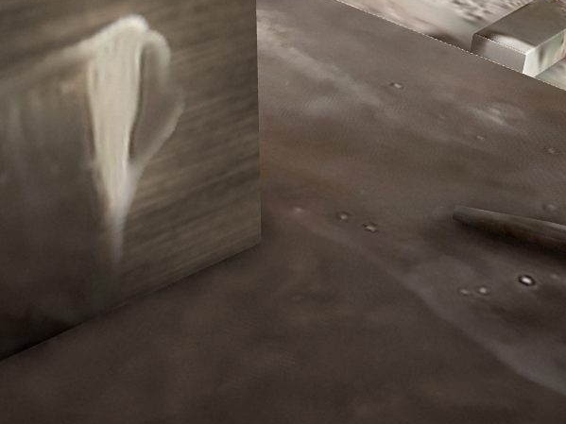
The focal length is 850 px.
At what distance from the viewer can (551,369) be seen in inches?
12.51

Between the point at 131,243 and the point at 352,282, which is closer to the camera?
the point at 131,243

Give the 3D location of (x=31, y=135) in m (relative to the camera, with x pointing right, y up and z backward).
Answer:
(-0.082, 0.025, -0.278)

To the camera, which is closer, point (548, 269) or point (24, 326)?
point (24, 326)

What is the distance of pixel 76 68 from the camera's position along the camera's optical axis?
0.28m

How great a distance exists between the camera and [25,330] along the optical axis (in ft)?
1.05

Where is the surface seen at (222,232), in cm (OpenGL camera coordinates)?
(-2.5, -0.9, -35.6)

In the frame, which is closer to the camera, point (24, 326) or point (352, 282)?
point (24, 326)

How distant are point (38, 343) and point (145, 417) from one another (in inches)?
2.24

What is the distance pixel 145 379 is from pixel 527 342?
14.6cm

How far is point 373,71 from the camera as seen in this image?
0.49m

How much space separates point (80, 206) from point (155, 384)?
7.1 cm

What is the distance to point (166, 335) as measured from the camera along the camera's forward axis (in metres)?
0.33

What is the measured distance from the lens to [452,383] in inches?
12.30

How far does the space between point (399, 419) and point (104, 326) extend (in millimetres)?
120

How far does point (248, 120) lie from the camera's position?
332 millimetres

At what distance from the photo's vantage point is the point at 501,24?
566mm
